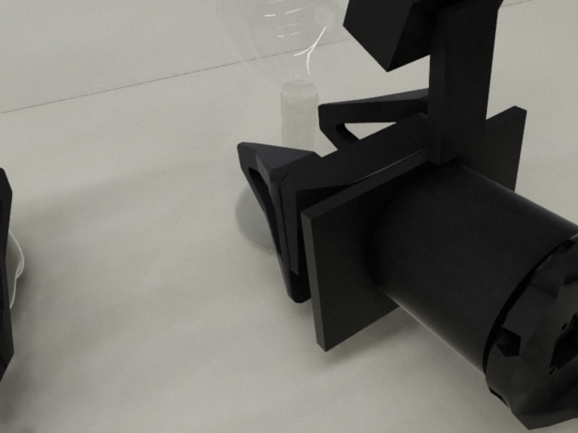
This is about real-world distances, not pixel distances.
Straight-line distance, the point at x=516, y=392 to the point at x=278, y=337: 12 centimeters.
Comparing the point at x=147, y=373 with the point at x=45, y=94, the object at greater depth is the point at x=45, y=94.
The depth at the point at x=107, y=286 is 28 centimeters.
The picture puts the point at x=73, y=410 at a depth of 24 centimeters.
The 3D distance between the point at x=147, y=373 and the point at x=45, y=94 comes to 23 centimeters.
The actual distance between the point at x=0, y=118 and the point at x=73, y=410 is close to 22 centimeters.
